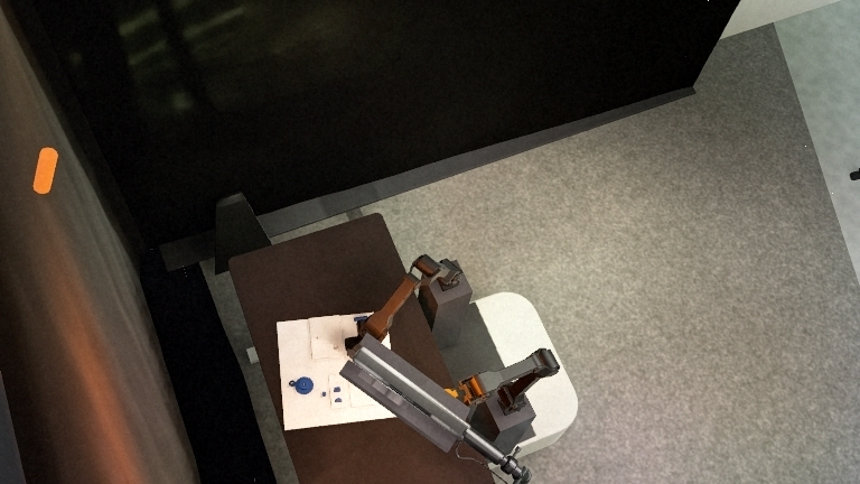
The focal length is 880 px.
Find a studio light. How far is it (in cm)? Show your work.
Position in the image: (409, 383)
Endpoints: (425, 438), (454, 397)
Apparent span = sqrt((454 - 425)**2 + (438 - 397)**2) = 50 px
Real span ~ 13.9 cm
Distance from the camera = focal length * real span / apparent span = 880 * 13.9 / 50 = 244.6 cm
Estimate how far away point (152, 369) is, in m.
3.200
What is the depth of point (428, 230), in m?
4.273
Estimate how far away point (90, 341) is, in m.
2.018
